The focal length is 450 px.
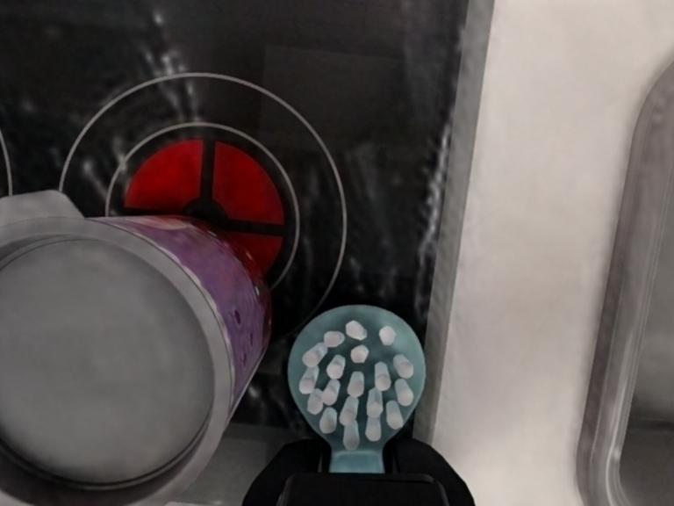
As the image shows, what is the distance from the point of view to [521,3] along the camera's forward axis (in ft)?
0.450

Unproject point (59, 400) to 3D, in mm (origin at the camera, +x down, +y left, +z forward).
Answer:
(33, 61, 102)

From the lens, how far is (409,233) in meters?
0.143

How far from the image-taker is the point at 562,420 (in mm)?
152

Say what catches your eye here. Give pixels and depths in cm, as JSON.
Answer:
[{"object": "blue dish brush", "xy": [354, 377], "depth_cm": 12.6}]

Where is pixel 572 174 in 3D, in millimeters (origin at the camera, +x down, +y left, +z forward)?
(-25, -76, 143)

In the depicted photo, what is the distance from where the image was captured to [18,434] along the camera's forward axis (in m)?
0.104

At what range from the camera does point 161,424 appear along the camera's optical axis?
0.335ft

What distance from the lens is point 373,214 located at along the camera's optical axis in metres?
0.142

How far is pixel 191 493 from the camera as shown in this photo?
0.156 meters

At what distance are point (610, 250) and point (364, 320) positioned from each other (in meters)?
0.084

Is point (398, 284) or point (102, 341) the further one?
point (398, 284)

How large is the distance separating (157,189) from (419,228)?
0.083 m

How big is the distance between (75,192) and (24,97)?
0.105ft

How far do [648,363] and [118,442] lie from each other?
228mm

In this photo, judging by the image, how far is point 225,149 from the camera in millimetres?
142

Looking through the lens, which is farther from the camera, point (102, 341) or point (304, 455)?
point (304, 455)

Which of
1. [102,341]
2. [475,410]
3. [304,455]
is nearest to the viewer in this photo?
[102,341]
